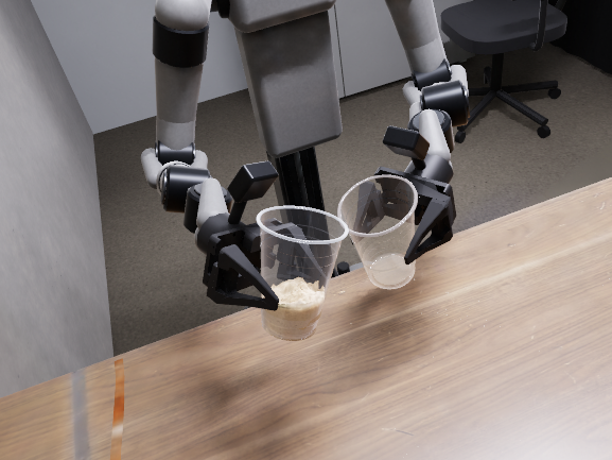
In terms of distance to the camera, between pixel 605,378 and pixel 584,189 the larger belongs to pixel 584,189.
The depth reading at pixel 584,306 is 77.9 centimeters.
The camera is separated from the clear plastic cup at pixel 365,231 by 72.0 centimeters.
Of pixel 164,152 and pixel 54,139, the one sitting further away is pixel 54,139.
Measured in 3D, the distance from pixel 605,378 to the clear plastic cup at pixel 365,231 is 34.0 centimeters.
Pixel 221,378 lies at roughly 77.6 centimeters from the camera.
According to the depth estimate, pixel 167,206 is 74.3 centimeters from the camera.
